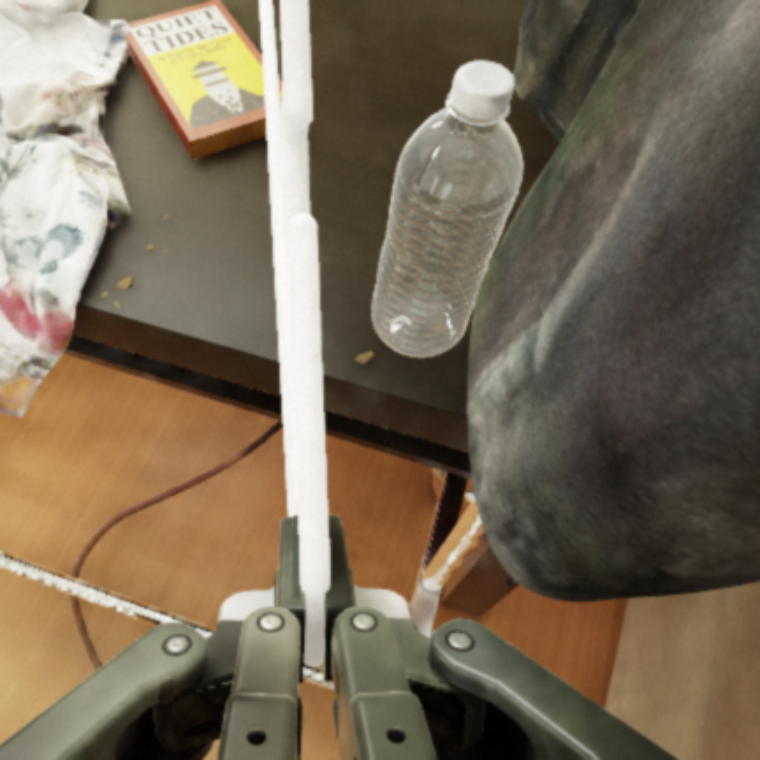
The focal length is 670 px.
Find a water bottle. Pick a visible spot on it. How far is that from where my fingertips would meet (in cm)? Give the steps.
Where the fingertips would meet: at (311, 547), depth: about 18.2 cm
Water bottle: at (435, 264), depth: about 38.5 cm
Ahead = object depth - fingertip depth = 38.5 - 18.2 = 20.3 cm
Right of the fingertips: about 7.8 cm
Down from the fingertips: about -11.1 cm
Distance = sqrt(ahead^2 + right^2 + down^2) = sqrt(20.3^2 + 7.8^2 + (-11.1)^2) = 24.4 cm
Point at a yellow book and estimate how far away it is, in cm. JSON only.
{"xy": [206, 55], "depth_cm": 62.4}
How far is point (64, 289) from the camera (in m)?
0.491
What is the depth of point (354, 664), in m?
0.125
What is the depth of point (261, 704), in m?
0.112
